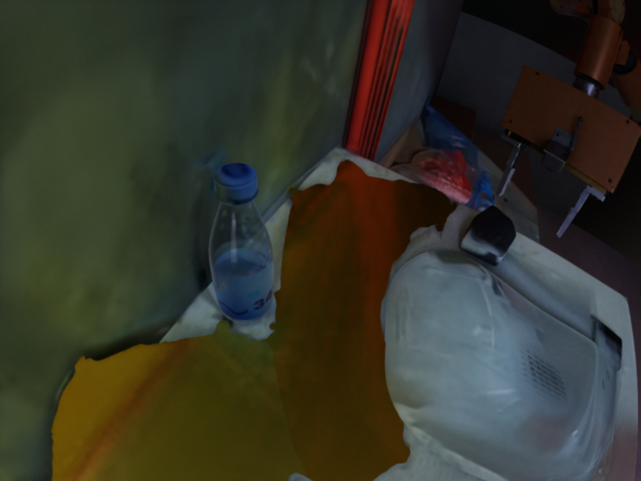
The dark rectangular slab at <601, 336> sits 32 centimeters from the camera.
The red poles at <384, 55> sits 44 centimeters from the camera.
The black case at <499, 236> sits 41 centimeters from the camera.
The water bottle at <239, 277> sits 25 centimeters from the camera.
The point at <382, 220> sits 42 centimeters from the camera.
